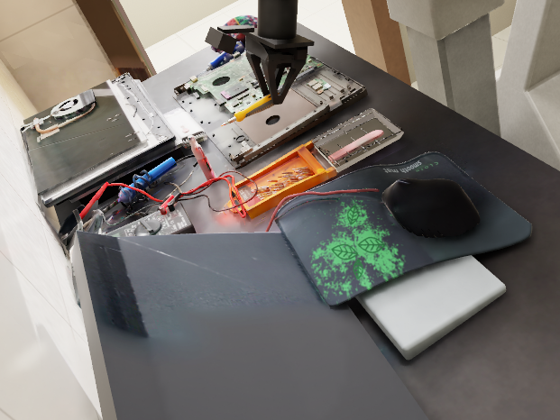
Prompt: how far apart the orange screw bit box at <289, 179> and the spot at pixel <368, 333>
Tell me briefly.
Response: 32.1 cm or so.

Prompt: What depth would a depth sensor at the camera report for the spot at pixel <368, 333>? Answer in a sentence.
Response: The spot at pixel <368, 333> sits about 60.4 cm away.

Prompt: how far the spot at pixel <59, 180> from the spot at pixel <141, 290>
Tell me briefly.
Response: About 46.9 cm.

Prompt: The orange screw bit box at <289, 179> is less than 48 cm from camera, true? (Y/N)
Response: N

